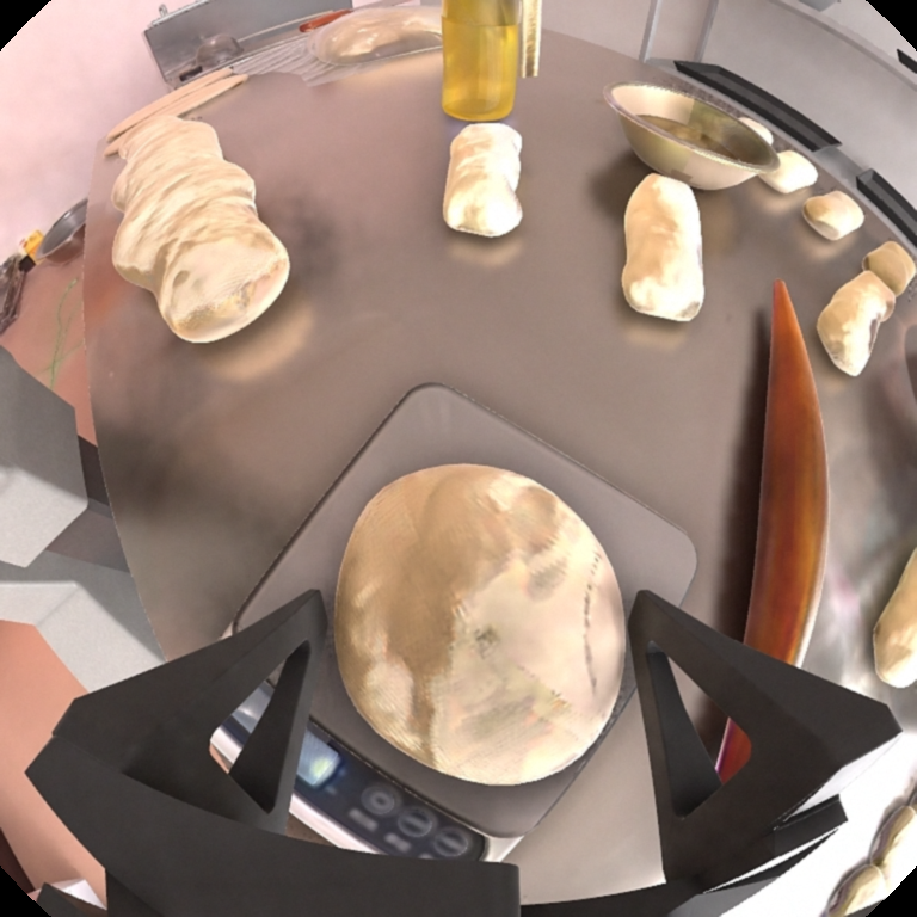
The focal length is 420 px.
Q: How should I move — left/right, up/down — so the gripper aims at the long cream dough rope at pixel (x=194, y=235) in millimetres? Use a full sentence.
A: Aiming the tool tip at the long cream dough rope at pixel (x=194, y=235) without moving forward requires 162mm left and 125mm up.
Q: to reach the yellow oil bottle at pixel (x=482, y=51) the gripper should move how much each direction in its frame
Answer in millimetres. Use a full sentence.
A: To touch the yellow oil bottle at pixel (x=482, y=51), the robot must shift its gripper 5mm right, 294mm up and 262mm forward.
Q: What is the Euclidean distance from the gripper fingertips to the spot at (x=759, y=548) in millimetres? Use a full sentence.
A: From the fingertips, the distance to the spot at (x=759, y=548) comes to 130mm.
Q: Tell the distance of the fingers tips to the spot at (x=158, y=352). Answer in millimetres. Use a full sentence.
A: From the fingertips, the distance to the spot at (x=158, y=352) comes to 238mm.
Q: Fingertips: closer than 60mm to the brown tapered rolling pin at pixel (x=791, y=486)? (Y/N)
A: N.
Q: Which direction, left or right, aligns the end effector with the cream dough log at pixel (x=654, y=278)? Use a full sentence.
A: The side of the gripper that the cream dough log at pixel (x=654, y=278) is on is the right.
Q: Which way is the spot at (x=602, y=235), left or right of the gripper jaws? Use a full sentence.
A: Relative to my fingers, the spot at (x=602, y=235) is on my right.
